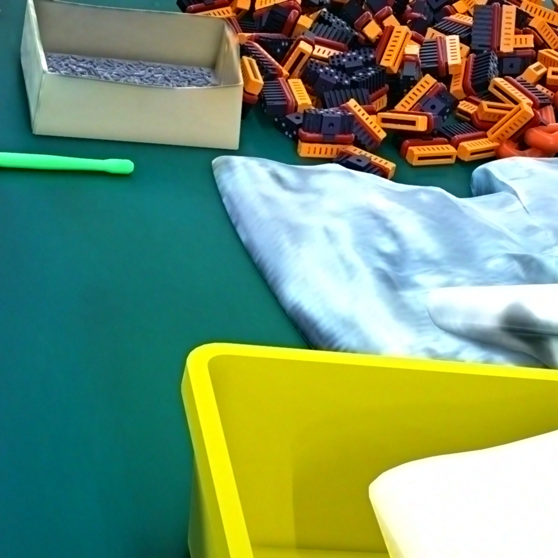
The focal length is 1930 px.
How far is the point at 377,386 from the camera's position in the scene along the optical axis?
2.847 ft

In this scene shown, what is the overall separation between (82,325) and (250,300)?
0.352 ft

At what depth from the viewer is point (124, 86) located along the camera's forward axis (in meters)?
1.209

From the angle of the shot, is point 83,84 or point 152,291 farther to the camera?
point 83,84

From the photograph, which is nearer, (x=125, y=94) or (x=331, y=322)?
(x=331, y=322)

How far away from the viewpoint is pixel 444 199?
1.148 metres

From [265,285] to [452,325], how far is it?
120 mm

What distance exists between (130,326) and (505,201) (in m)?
0.275

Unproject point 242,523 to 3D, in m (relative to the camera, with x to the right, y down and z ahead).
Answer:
(-0.014, 0.094, 0.745)

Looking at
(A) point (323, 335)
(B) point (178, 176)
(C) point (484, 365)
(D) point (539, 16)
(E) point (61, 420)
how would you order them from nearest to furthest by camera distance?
(C) point (484, 365) < (E) point (61, 420) < (A) point (323, 335) < (B) point (178, 176) < (D) point (539, 16)

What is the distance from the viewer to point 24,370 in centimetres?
98.2

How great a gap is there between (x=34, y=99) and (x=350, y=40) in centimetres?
25.4

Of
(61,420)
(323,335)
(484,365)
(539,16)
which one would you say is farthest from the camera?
(539,16)

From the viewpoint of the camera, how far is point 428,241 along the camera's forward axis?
3.673ft

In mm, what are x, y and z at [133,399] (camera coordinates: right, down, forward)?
(-74, 61, 979)

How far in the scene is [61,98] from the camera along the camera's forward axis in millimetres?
1200

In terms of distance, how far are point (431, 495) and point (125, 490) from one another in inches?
8.40

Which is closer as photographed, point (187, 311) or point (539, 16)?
point (187, 311)

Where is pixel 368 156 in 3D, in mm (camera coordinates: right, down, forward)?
(58, -79, 1250)

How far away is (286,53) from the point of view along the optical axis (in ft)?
4.415

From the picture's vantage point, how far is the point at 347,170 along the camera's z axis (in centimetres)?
117.6

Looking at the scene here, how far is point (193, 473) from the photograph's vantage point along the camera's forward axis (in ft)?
2.825

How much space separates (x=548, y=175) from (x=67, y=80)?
0.306 m
